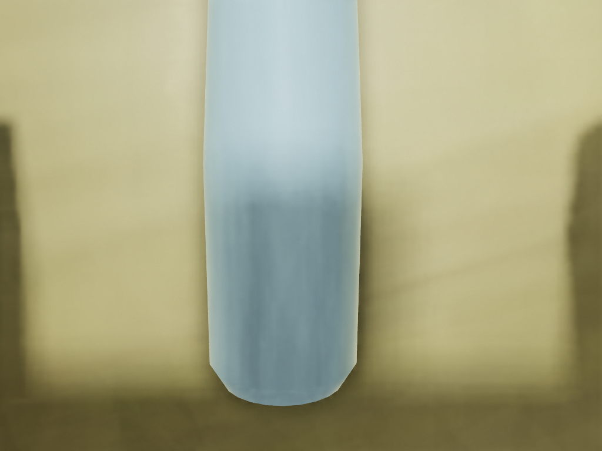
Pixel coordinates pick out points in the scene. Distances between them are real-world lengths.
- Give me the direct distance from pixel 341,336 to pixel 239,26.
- A string stretched from pixel 341,336 to pixel 239,26 would measure 1.7 inches.
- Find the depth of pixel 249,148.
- The z-distance from the camera to pixel 249,148 is 2.8 inches.
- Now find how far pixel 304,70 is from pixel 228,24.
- Pixel 304,70 lies at a distance from pixel 228,24 of about 0.4 inches.
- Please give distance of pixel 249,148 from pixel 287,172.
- The estimated distance from pixel 287,172 to pixel 249,148 is 0.2 inches.
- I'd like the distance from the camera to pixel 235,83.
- The z-distance from the camera to pixel 235,83 is 2.8 inches.
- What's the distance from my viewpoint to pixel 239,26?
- Pixel 239,26 has a depth from the camera of 2.8 inches.
